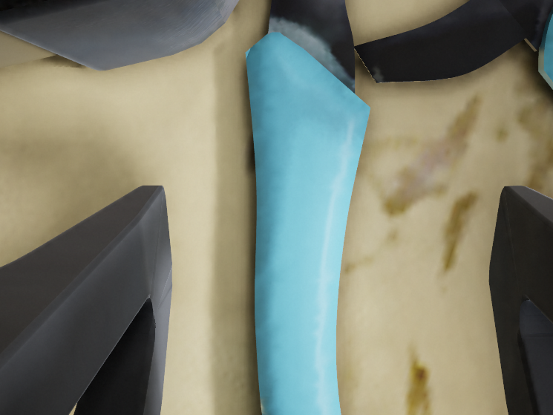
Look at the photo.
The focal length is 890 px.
> Seen from the camera, which is farther off, point [110, 205] or point [203, 31]?
Point [203, 31].
> How far is point [526, 223] from where the picture was taken? Report lengths in centimetres. No need to be exact.
Around 9 centimeters.
> How far off is point [542, 237] from whoever took this picture? Report lengths in centimetres. No need to be exact.
Around 9 centimeters.
> How far away from the viewer does point [166, 262] sit? Report lengths in centimetres. No need to be exact.
Around 11 centimeters.
> Now find how far point [166, 262] is from point [542, 237]. Report lengths in centimetres. No need to be exact.
Around 4 centimeters.
> Guess how far point [45, 291] is from the lens. Report lengths in centimetres. No need to be exact.
Around 7 centimeters.
